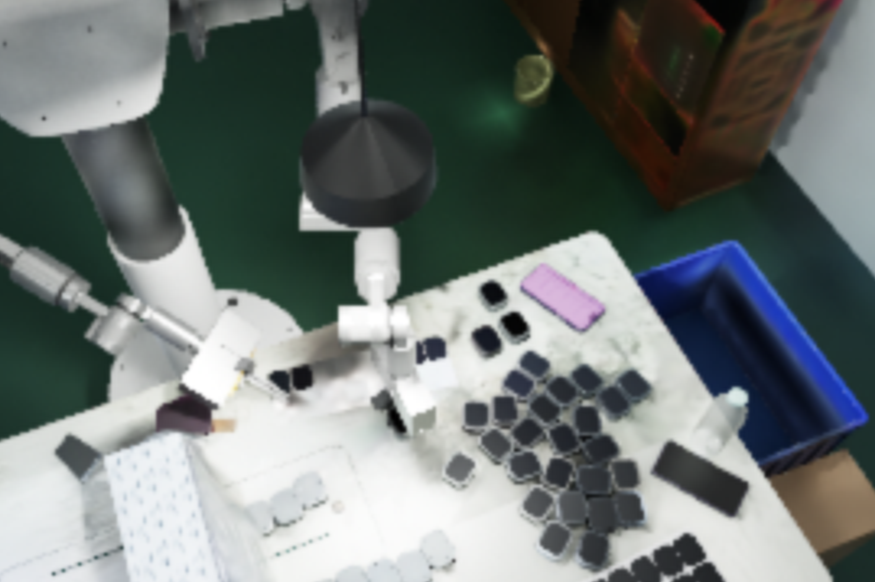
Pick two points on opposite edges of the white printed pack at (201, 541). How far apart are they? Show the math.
Physical span ~ 21.8 cm
Endpoints: (127, 558), (259, 529)
Span in pixels = sqrt((259 - 127)**2 + (558 - 529)**2) = 135 px
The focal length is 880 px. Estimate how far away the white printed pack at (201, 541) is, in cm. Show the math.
Distance = focal length * physical span / span in pixels = 880 * 21.8 / 135 = 142.1 cm
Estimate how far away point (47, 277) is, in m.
1.53
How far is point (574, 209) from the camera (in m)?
2.79
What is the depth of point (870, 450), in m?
2.34
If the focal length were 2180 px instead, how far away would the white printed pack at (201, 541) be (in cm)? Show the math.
Distance = focal length * physical span / span in pixels = 2180 * 21.8 / 135 = 352.0 cm
